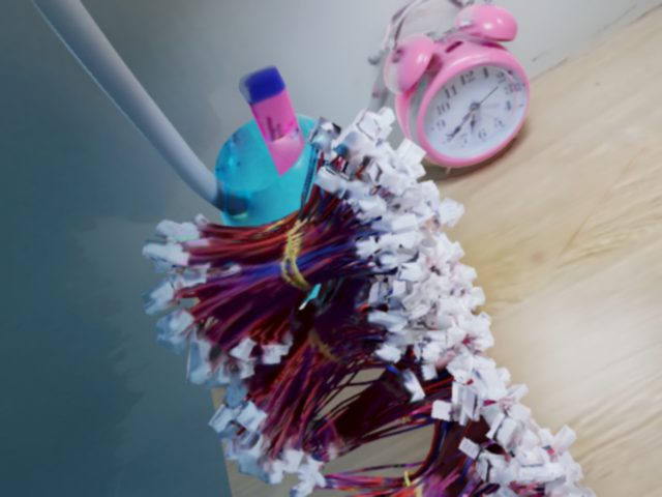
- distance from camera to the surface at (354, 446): 24.4 centimetres
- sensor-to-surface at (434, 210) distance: 20.6 centimetres
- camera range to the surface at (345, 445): 23.8 centimetres
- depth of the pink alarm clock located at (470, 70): 30.1 centimetres
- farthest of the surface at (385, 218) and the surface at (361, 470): the surface at (361, 470)
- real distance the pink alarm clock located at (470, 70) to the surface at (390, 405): 21.2 centimetres
